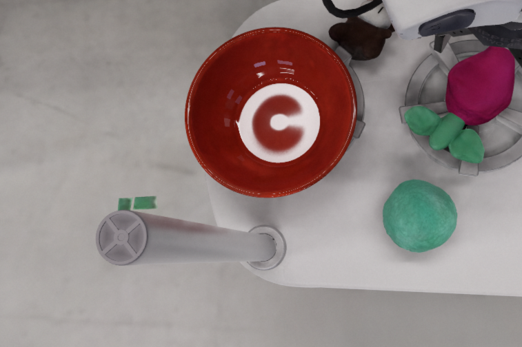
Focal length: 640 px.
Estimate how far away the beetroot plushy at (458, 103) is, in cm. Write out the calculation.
Actual size ≈ 10.2 cm
Edge pixels: (436, 150), (485, 49)
Apparent size = √((485 - 436)² + (150 - 49)²) = 112 px
Distance from the camera = focal length · actual size / apparent size = 640 · 10.2 / 112 = 58.3 cm
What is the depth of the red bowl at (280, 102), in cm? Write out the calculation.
Actual size ≈ 15.9 cm
Edge pixels: (184, 112), (357, 112)
Apparent size = 357 - 184 = 173 px
Distance from the camera = focal length · actual size / apparent size = 640 · 15.9 / 173 = 58.8 cm
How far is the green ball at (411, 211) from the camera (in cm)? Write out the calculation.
Actual size ≈ 6.3 cm
Edge pixels: (389, 196), (449, 237)
Apparent size = √((449 - 389)² + (237 - 196)²) = 73 px
Distance from the camera = focal length · actual size / apparent size = 640 · 6.3 / 73 = 55.2 cm
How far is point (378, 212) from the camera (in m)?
0.619
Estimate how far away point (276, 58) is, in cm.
62.4
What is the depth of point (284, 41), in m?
0.604
